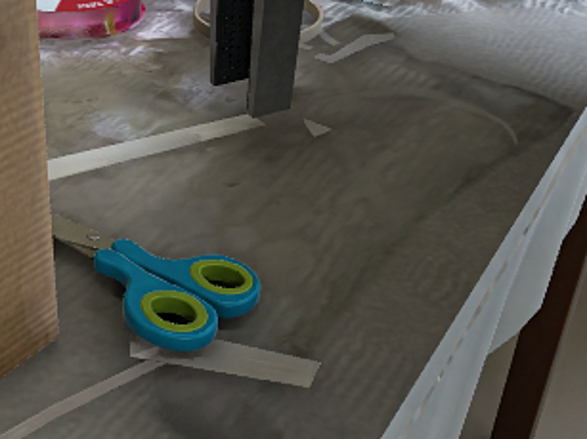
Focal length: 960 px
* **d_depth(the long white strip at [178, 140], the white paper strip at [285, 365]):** 4.8 inches.
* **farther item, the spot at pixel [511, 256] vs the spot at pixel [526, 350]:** The spot at pixel [526, 350].
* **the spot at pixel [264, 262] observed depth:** 15.4 inches.
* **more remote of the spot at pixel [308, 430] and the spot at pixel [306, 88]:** The spot at pixel [306, 88].
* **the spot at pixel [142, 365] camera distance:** 13.1 inches.
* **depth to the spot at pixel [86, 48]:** 21.5 inches.
